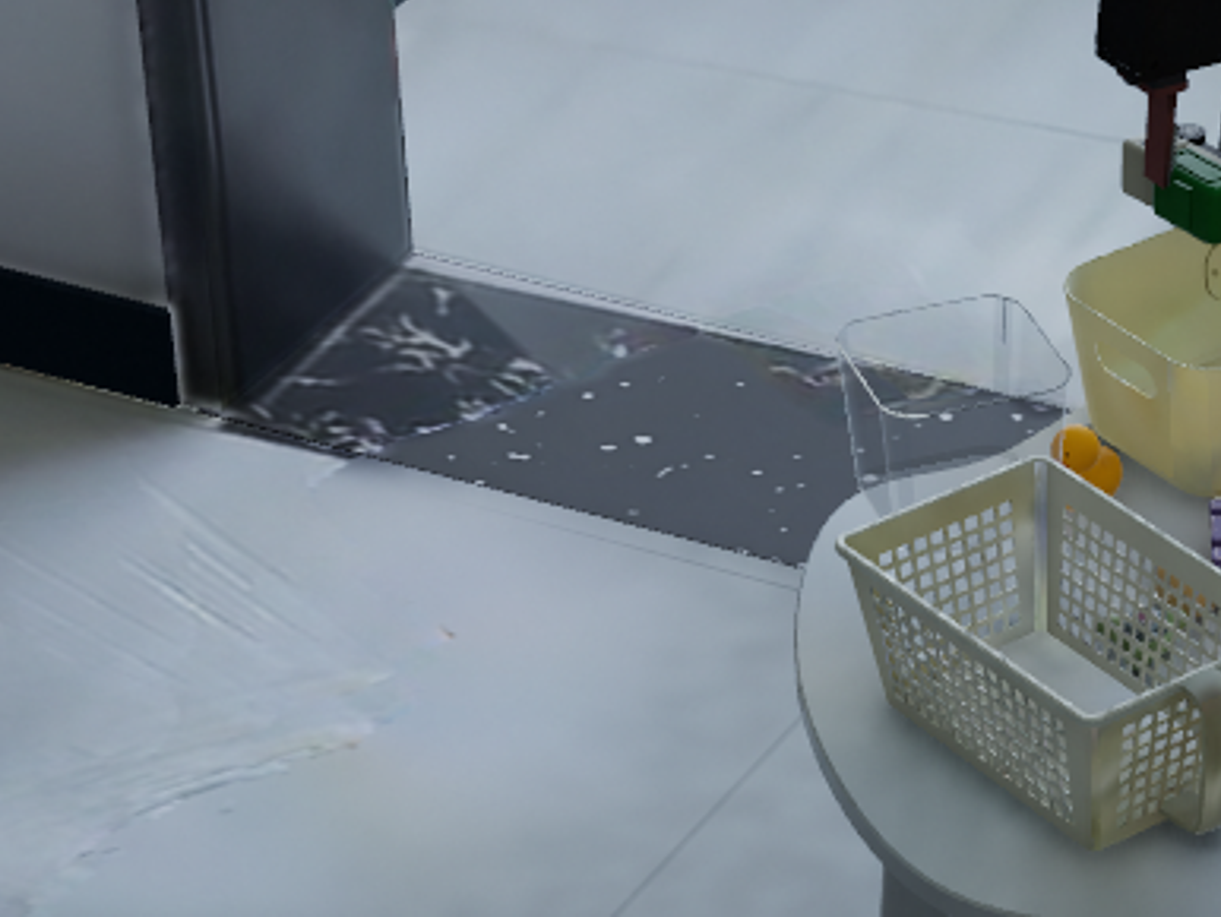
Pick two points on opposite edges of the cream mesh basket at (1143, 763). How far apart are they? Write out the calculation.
Actual size ≈ 17.3 cm
Opposite edges: (974, 766), (1141, 516)
Apparent size = √((1141 − 974)² + (766 − 516)²) = 301 px
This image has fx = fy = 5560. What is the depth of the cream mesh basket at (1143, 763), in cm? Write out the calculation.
Depth = focal length × actual size / apparent size = 5560 × 17.3 / 301 = 319.6 cm
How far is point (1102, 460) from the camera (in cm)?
338.9
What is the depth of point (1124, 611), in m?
3.203
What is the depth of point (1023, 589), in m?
3.255
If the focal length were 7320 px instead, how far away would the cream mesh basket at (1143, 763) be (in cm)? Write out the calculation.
Depth = focal length × actual size / apparent size = 7320 × 17.3 / 301 = 420.7 cm
